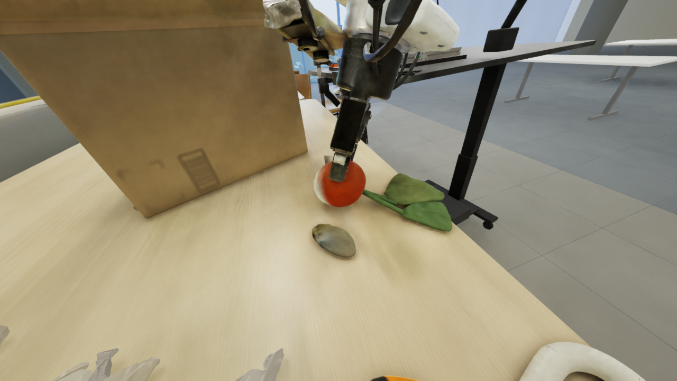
Q1. Of the spot at (396, 226) and the spot at (239, 135), which has the smaller depth?
A1. spot at (396, 226)

Q2. If you measured straight from the spot at (389, 192) to the spot at (162, 80) with a ruler, what would you get in cm?
A2. 37.2

Q3. Can you tell how far the spot at (117, 250) is from the camera in cm?
A3. 29.5

Q4. Distance of the spot at (439, 369) from the lens in cm?
A4. 16.0

Q5. Give the 3D distance separating the spot at (439, 369) and the spot at (239, 135). Measure in cm.
A5. 42.7

Q6. What depth does the camera see the spot at (162, 80) at in cm?
A6. 29.3

Q7. quick q: the spot at (76, 59) under 50 cm from the cam? Write 1 for yes and 0 for no.
A7. 1

